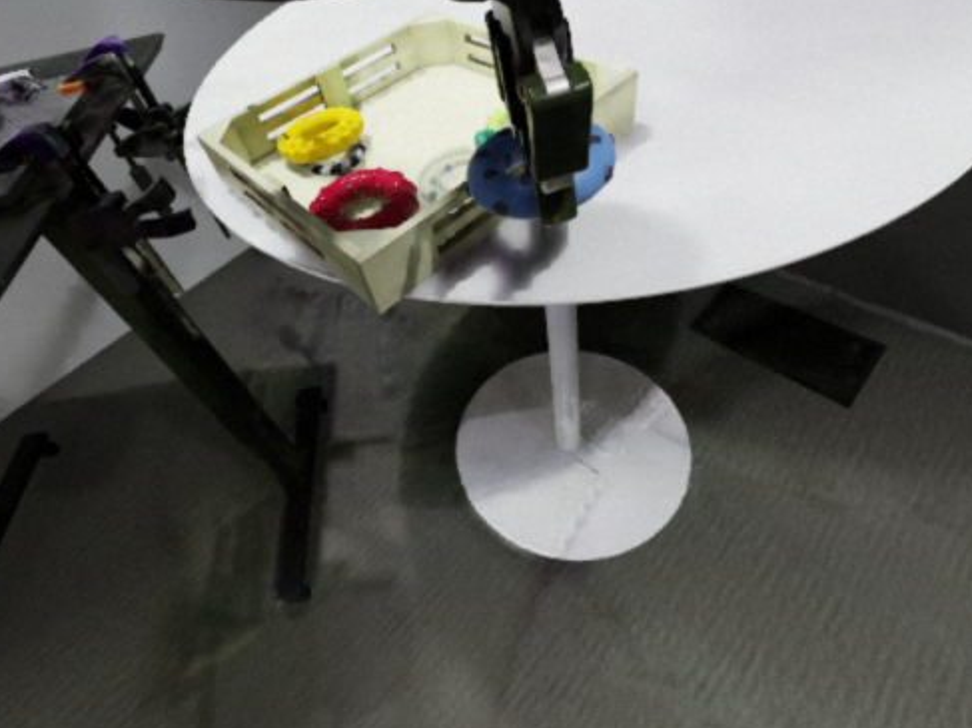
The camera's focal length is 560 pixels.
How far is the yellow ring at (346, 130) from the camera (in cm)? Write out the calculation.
Real span ≈ 8.7 cm
Edges: (279, 152), (363, 118)
Span in the image = sqrt((363 - 279)^2 + (152 - 118)^2) = 91 px
Depth = focal length * real span / span in the image = 560 * 8.7 / 91 = 53.5 cm
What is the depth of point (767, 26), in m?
0.59
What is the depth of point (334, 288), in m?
2.01
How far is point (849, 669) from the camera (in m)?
1.07
